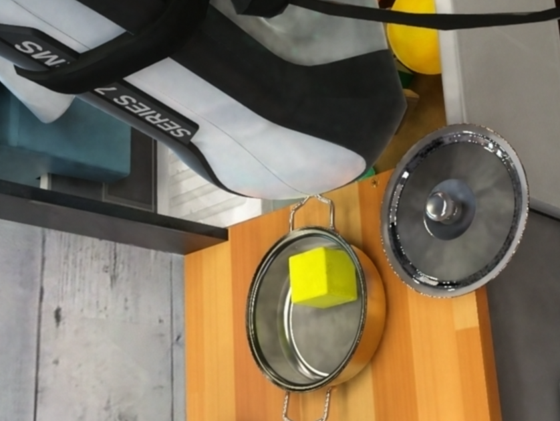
### I'd like the distance from the camera to the yellow block at (325, 271). Reply in plain English.
54.2 centimetres from the camera.

### From where this photo was taken, how far away is the small steel pan at (287, 332)? Reply in plain English.
Around 59.6 centimetres.

### Estimate the camera's range to the surface at (472, 128). Reply in plain English.
Roughly 52.0 centimetres from the viewpoint.

### Say the depth of the steel pot lid at (463, 198). Reply in plain English.
The steel pot lid at (463, 198) sits about 51.4 centimetres away.

